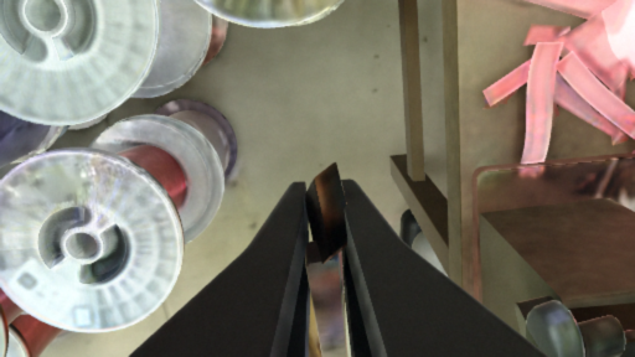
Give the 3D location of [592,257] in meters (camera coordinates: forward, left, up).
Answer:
(0.237, -0.128, -0.037)

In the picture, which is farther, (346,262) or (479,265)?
(479,265)

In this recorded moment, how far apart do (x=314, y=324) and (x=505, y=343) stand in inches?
5.20

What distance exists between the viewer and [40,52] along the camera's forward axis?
1.525 feet

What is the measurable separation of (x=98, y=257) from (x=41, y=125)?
0.244m

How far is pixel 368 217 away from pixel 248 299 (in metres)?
0.031

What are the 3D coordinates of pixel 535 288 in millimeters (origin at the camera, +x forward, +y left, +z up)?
(235, -100, -50)

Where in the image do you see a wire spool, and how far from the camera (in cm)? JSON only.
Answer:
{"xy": [76, 272], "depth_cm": 53.4}

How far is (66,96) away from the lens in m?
0.475

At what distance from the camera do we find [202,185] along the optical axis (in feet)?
2.411

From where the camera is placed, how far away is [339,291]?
10.4 centimetres

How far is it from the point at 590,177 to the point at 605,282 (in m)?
0.108

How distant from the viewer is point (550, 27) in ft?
0.939

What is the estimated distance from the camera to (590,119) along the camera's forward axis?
0.301 meters

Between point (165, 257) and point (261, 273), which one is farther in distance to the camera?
point (165, 257)

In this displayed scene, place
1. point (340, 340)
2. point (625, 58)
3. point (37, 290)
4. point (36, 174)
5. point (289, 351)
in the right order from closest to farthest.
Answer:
point (289, 351) < point (340, 340) < point (625, 58) < point (36, 174) < point (37, 290)

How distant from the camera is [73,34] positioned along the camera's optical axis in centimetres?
47.3

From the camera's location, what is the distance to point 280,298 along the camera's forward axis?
6.4 centimetres
